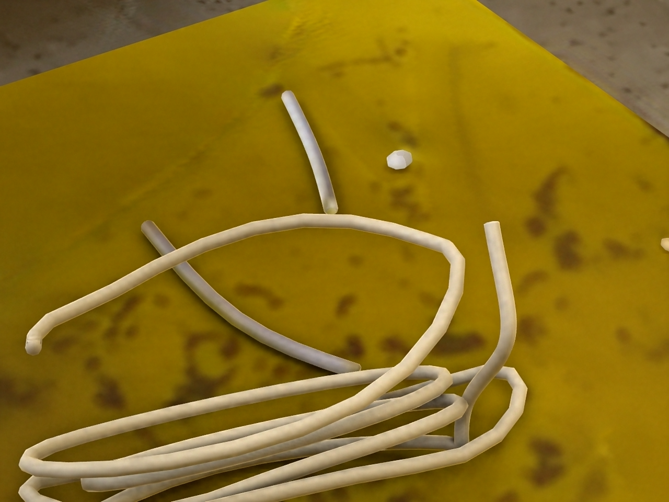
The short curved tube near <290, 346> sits 28.4 cm from the camera.
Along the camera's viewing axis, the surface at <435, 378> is 26.2 cm out.
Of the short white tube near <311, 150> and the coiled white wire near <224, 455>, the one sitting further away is the short white tube.
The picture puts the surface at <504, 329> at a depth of 23.8 cm.
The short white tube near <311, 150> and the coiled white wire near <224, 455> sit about 12.7 cm from each other.
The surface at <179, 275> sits 29.9 cm from the camera.
